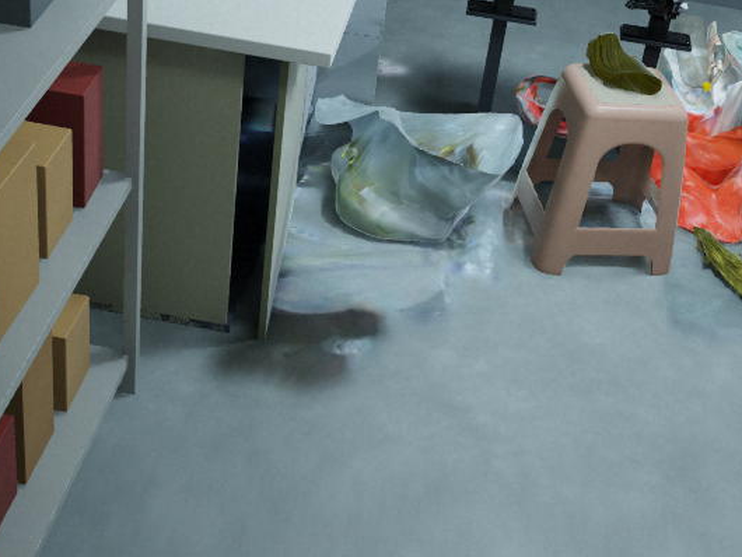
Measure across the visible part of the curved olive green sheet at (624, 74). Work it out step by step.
Actual size ≈ 20.2 cm
Opposite edges: (592, 40), (644, 95)
Size in the image = √((644 − 592)² + (95 − 40)²) = 76 px
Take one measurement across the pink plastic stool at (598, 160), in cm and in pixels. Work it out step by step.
Actual size ≈ 45.6 cm
Opposite edges: (591, 254), (605, 82)
Size in the image = √((605 − 591)² + (254 − 82)²) = 173 px
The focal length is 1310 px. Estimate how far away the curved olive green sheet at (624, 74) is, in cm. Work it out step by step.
Depth = focal length × actual size ÷ size in the image = 1310 × 20.2 ÷ 76 = 348.2 cm
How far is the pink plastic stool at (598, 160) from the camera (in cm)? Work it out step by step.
Depth = focal length × actual size ÷ size in the image = 1310 × 45.6 ÷ 173 = 345.3 cm
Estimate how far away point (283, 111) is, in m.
2.780
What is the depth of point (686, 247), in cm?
368.5
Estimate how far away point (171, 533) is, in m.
2.581
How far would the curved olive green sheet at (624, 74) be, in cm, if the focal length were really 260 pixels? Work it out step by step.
Depth = focal length × actual size ÷ size in the image = 260 × 20.2 ÷ 76 = 69.1 cm
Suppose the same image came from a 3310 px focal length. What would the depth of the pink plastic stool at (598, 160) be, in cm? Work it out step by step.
Depth = focal length × actual size ÷ size in the image = 3310 × 45.6 ÷ 173 = 872.5 cm
